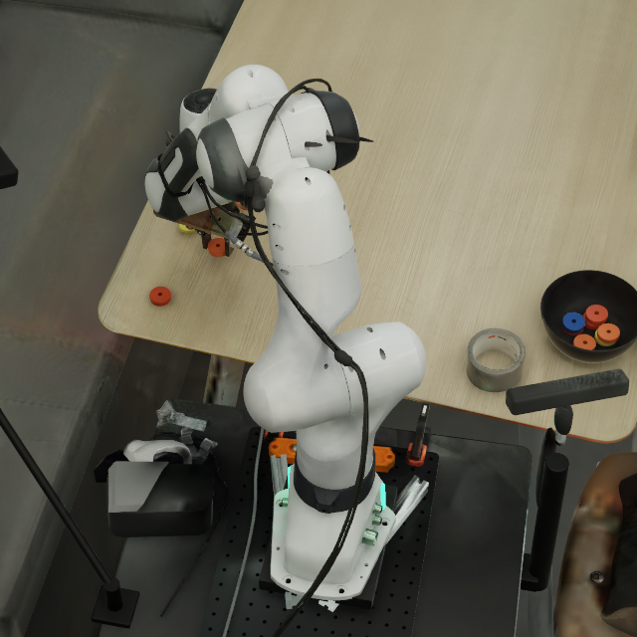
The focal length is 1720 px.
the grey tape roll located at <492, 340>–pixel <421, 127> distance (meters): 0.53
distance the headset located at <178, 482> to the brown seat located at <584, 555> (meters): 0.72
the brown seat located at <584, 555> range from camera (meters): 2.86
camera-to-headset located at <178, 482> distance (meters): 2.61
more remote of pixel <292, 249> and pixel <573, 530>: pixel <573, 530>
